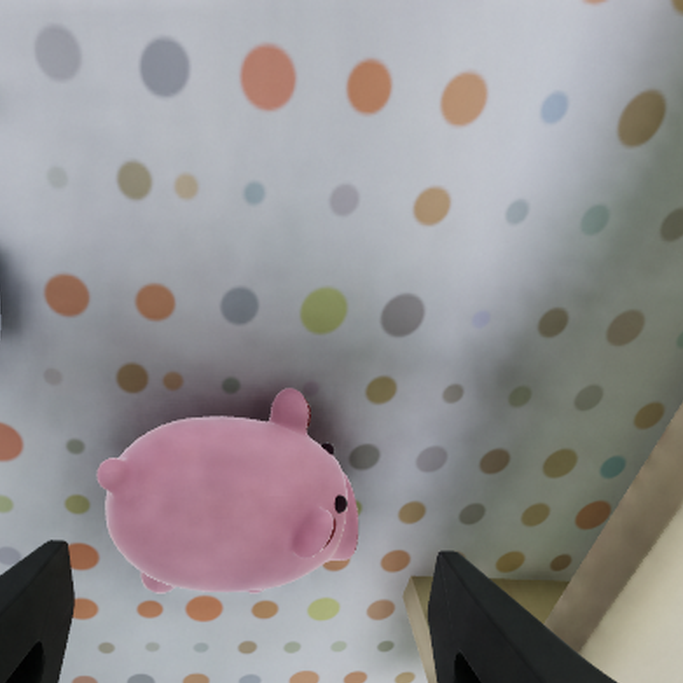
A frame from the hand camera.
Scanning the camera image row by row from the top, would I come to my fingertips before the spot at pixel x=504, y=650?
yes
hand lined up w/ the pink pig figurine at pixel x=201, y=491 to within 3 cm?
yes
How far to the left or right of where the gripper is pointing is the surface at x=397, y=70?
right by 2.2 cm
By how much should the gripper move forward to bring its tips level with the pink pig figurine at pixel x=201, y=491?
around 0.7 cm
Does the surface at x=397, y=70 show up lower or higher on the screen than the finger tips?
higher
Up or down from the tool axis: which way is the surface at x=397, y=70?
up
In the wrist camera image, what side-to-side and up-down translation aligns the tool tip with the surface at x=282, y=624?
right by 0.6 cm; down by 6.1 cm
